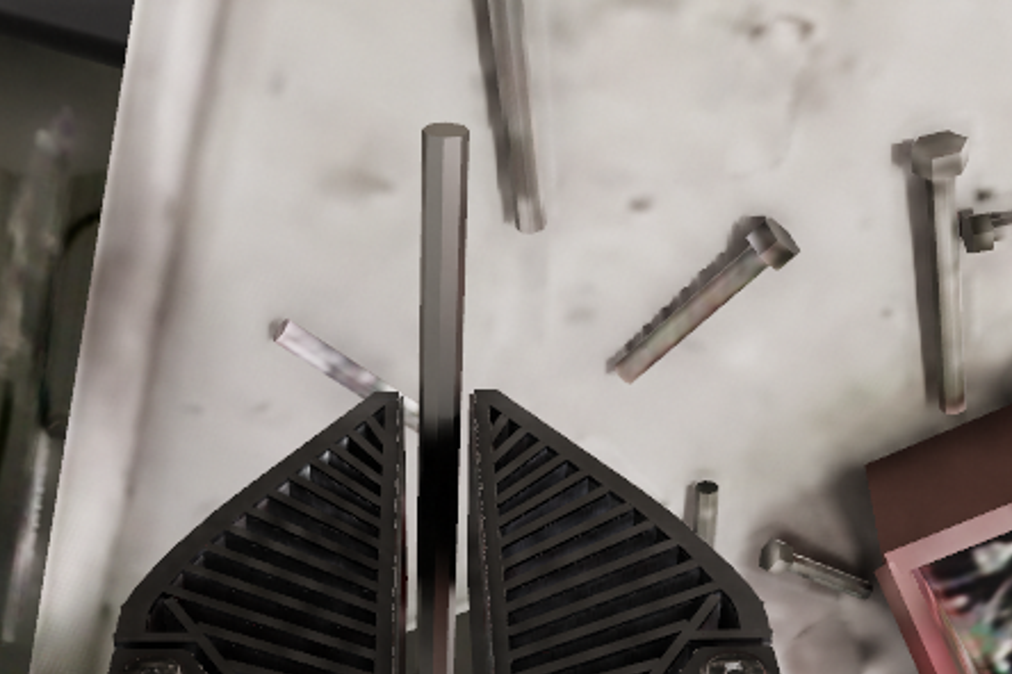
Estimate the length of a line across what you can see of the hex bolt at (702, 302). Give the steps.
Real span ≈ 3.7 cm
Endpoints: (617, 373), (788, 231)
Span in pixels = sqrt((788 - 617)^2 + (373 - 231)^2) = 222 px
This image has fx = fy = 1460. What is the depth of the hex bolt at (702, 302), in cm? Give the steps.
Distance from the camera = focal length * real span / span in pixels = 1460 * 3.7 / 222 = 24.3 cm
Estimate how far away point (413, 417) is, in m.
0.254
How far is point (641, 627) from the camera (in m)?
0.130
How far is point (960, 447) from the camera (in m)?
0.255
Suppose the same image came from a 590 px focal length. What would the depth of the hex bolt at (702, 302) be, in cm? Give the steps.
Distance from the camera = focal length * real span / span in pixels = 590 * 3.7 / 222 = 9.8 cm
